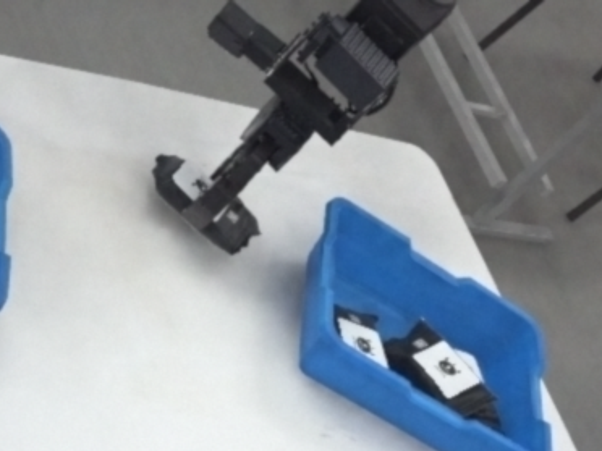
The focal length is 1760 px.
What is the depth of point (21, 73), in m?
1.863
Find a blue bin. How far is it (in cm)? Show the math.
Position in the image: (505, 348)
Opposite edges: (305, 274), (543, 417)
Apparent size = sqrt((543 - 305)^2 + (417 - 274)^2) = 278 px
Real size: about 31.4 cm
Distance = focal length * real size / apparent size = 1760 * 31.4 / 278 = 198.8 cm
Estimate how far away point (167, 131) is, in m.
1.967
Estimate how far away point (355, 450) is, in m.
1.851
